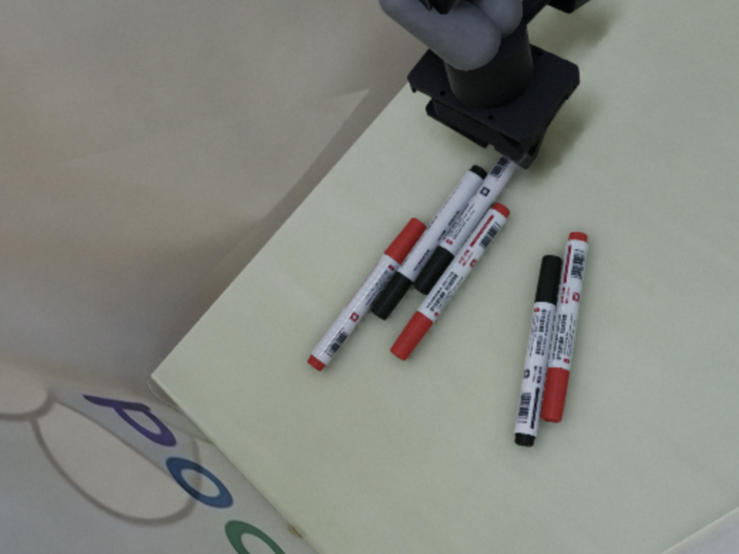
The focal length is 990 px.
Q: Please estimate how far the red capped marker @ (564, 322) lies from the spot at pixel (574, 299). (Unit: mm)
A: 19 mm
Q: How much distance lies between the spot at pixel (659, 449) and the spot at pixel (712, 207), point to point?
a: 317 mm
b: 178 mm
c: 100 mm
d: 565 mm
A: b
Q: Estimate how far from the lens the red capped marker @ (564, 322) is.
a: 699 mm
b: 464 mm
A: a
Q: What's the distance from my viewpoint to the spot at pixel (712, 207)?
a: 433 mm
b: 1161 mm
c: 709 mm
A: c
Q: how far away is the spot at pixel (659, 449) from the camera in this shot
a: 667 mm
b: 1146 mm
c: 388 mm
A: a
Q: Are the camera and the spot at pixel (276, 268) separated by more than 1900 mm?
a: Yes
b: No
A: b
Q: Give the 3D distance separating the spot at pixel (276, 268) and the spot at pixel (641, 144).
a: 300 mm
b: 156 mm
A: a
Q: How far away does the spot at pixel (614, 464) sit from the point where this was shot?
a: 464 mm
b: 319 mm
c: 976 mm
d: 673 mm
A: d
